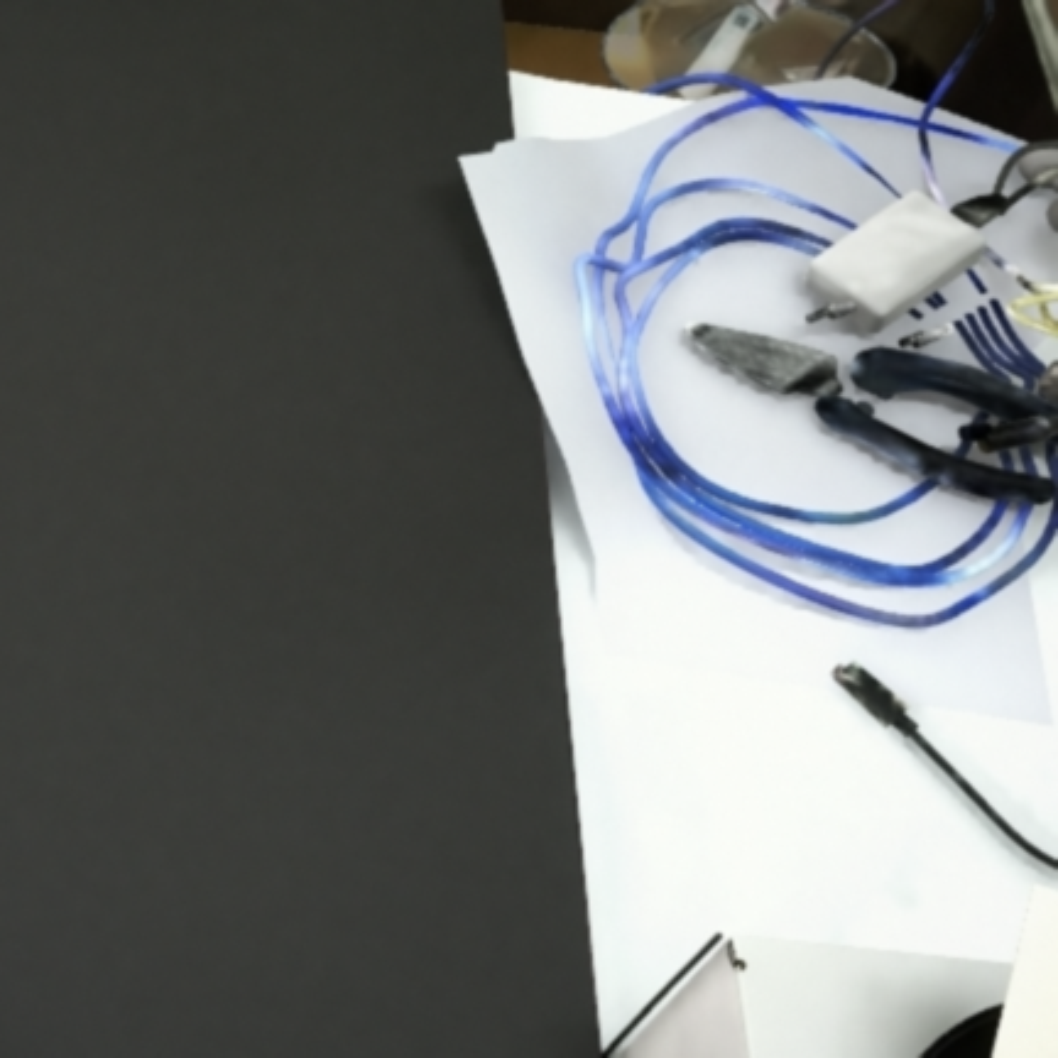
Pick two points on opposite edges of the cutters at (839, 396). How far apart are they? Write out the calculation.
Physical span: about 14.8 cm
Edge pixels: (714, 325), (1028, 504)
Span in pixels = sqrt((1028 - 714)^2 + (504 - 325)^2) = 361 px
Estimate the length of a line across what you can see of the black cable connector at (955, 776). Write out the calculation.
Physical span: about 10.3 cm
Edge pixels: (845, 666), (1038, 859)
Span in pixels = sqrt((1038 - 845)^2 + (859 - 666)^2) = 273 px
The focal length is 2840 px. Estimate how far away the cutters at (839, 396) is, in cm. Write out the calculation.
Distance from the camera = focal length * physical span / span in pixels = 2840 * 14.8 / 361 = 116.4 cm
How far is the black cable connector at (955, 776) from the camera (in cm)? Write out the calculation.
Distance from the camera = focal length * physical span / span in pixels = 2840 * 10.3 / 273 = 107.2 cm
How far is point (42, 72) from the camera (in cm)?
115.1
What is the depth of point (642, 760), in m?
1.076
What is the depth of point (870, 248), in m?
1.208
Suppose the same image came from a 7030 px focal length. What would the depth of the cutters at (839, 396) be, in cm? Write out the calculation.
Distance from the camera = focal length * physical span / span in pixels = 7030 * 14.8 / 361 = 288.2 cm
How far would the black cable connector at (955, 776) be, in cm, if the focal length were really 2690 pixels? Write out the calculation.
Distance from the camera = focal length * physical span / span in pixels = 2690 * 10.3 / 273 = 101.5 cm
